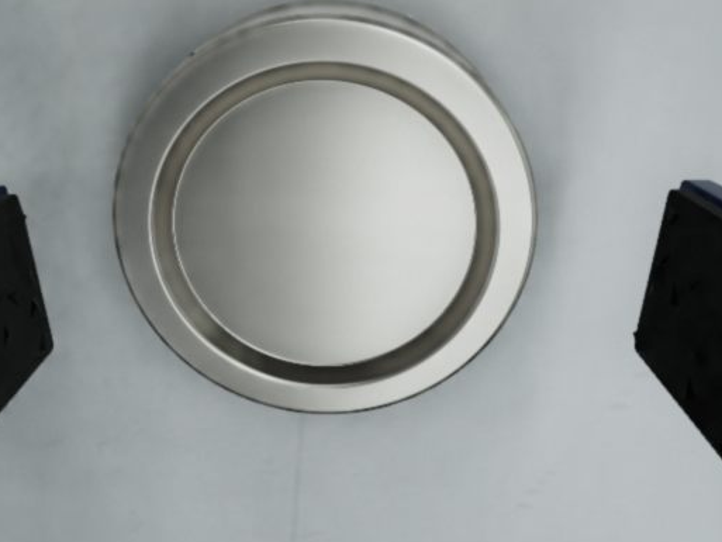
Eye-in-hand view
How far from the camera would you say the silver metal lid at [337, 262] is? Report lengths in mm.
107 mm.
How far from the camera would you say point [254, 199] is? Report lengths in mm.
102 mm.
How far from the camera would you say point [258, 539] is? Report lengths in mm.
156 mm.
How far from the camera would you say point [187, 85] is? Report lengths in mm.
90 mm.
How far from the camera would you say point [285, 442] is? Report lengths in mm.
143 mm.
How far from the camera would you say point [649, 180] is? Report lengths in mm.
119 mm.
